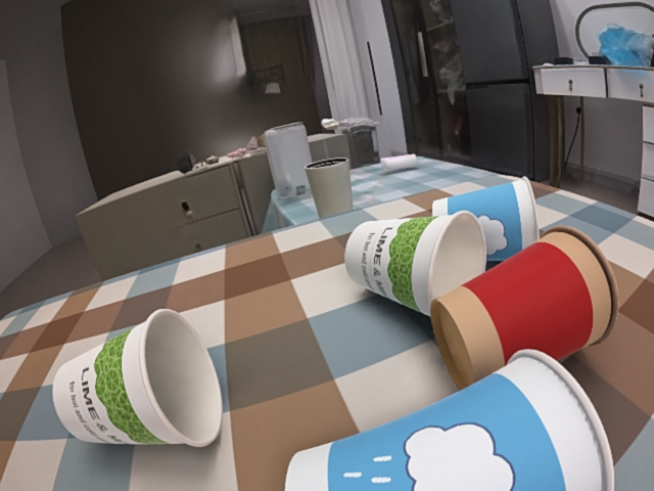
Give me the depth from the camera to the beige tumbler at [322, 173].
515 mm

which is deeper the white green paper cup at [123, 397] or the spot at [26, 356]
The spot at [26, 356]

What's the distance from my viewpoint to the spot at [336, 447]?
79 mm

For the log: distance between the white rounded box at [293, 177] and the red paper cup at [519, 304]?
799 mm

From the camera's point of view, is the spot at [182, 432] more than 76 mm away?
Yes

